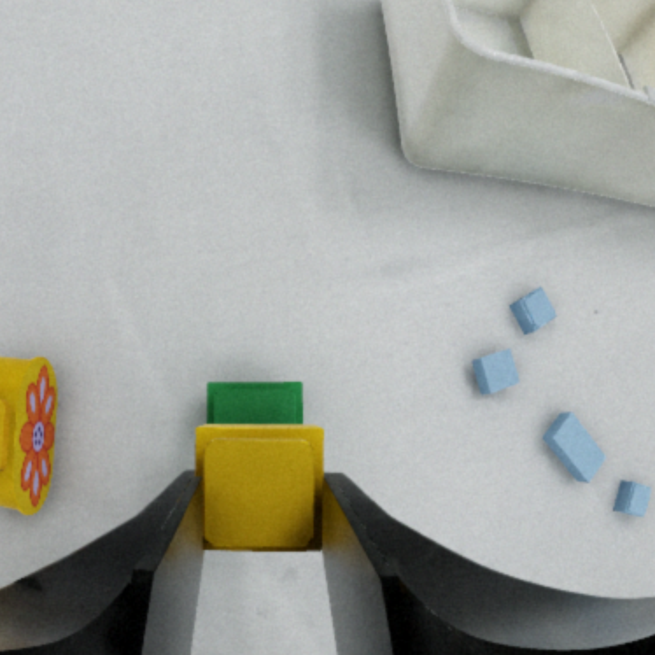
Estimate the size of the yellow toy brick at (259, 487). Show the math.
True span ~ 3.0 cm
Edge pixels: (203, 487), (323, 487)
Span in pixels = 323 - 203 = 120 px
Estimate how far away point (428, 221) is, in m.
0.214
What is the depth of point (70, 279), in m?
0.208
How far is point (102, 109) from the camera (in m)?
0.226
